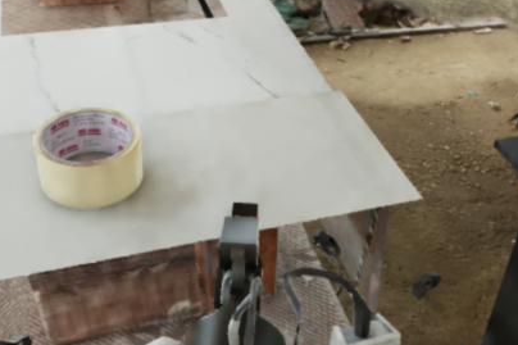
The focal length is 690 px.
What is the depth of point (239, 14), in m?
0.960
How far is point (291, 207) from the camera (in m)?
0.628
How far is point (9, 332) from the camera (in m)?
0.858
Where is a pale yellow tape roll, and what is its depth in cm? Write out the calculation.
Pixel: (96, 181)
Edge pixels: (36, 157), (142, 157)
Size in pixels = 142 - 36 = 106 px
True size ≈ 9.0 cm
Distance from the camera = focal length × true size / size in pixels = 690 × 9.0 / 106 = 58.6 cm
